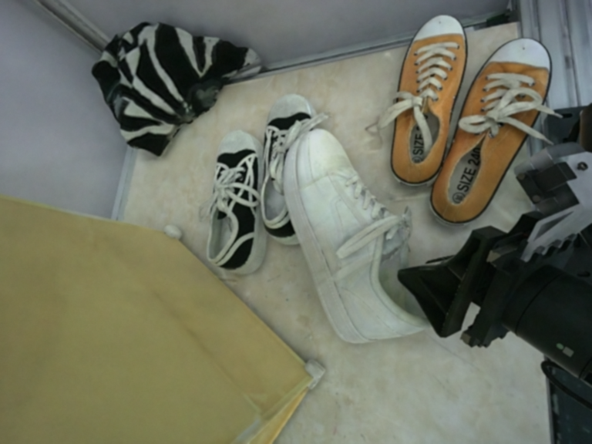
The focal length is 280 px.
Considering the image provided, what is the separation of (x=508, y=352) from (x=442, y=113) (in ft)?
0.931

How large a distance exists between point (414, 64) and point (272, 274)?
1.191 ft

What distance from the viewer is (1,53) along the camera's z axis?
44.8 cm

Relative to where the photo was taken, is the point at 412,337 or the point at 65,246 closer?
the point at 65,246

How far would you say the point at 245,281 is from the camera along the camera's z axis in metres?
0.453

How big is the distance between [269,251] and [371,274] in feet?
0.679

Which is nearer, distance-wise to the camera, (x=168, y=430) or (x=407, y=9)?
(x=168, y=430)

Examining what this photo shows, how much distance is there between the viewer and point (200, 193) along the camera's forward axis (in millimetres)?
532

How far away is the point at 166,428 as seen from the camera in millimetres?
180

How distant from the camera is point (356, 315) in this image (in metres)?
0.299

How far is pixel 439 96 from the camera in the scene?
34.4 centimetres

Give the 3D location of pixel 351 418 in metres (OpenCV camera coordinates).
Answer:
(0.070, 0.249, 0.353)

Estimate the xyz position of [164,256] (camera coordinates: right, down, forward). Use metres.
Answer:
(-0.196, 0.051, 0.414)

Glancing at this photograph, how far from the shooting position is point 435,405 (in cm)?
32.3

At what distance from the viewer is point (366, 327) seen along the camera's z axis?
0.295m

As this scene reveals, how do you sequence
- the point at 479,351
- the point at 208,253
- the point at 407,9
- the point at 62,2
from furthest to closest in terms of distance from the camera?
the point at 62,2 > the point at 407,9 > the point at 208,253 > the point at 479,351

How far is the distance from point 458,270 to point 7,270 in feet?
1.147
